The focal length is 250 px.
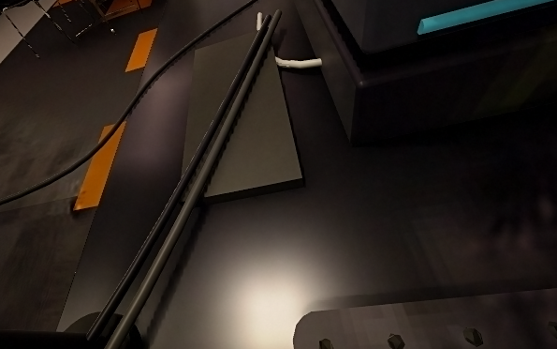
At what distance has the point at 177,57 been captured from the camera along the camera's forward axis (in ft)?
0.874

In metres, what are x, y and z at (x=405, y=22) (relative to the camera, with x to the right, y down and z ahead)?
(0.047, -0.058, 0.102)

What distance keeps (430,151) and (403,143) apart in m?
0.014

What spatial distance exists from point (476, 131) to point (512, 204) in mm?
46

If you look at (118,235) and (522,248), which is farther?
(118,235)

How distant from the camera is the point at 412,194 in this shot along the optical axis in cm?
14.1

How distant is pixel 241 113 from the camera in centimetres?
18.3

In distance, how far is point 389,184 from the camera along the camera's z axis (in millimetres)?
147

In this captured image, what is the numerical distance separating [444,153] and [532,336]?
3.46 inches

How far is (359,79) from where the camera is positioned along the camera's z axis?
12.7cm

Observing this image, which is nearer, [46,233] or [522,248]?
[522,248]

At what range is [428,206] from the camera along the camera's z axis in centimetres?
13.7

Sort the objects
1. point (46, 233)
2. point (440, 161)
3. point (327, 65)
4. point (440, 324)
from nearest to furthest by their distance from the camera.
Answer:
point (440, 324), point (440, 161), point (327, 65), point (46, 233)

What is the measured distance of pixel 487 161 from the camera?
146 millimetres

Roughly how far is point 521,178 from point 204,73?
0.742ft

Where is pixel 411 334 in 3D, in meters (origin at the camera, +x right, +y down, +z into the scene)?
(0.048, 0.059, 0.099)

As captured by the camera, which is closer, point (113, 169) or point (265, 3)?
point (113, 169)

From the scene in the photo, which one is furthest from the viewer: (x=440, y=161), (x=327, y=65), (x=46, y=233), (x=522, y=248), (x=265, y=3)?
(x=46, y=233)

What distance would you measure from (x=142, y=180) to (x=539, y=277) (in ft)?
0.724

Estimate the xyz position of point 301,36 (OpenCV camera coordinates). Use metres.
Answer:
(0.019, -0.134, 0.246)

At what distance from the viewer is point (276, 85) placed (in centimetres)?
19.3

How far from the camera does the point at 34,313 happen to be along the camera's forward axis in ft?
2.970

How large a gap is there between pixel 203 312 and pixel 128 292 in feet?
0.160
